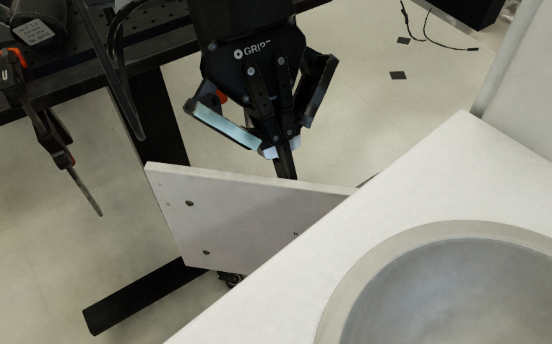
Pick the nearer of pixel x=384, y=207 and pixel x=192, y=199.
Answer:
pixel x=384, y=207
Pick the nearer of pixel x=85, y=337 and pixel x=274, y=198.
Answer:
pixel x=274, y=198
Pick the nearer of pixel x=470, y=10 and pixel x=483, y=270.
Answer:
pixel x=483, y=270
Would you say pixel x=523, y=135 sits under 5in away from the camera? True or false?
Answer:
false
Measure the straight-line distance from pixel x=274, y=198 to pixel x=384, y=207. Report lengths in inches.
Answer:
6.0
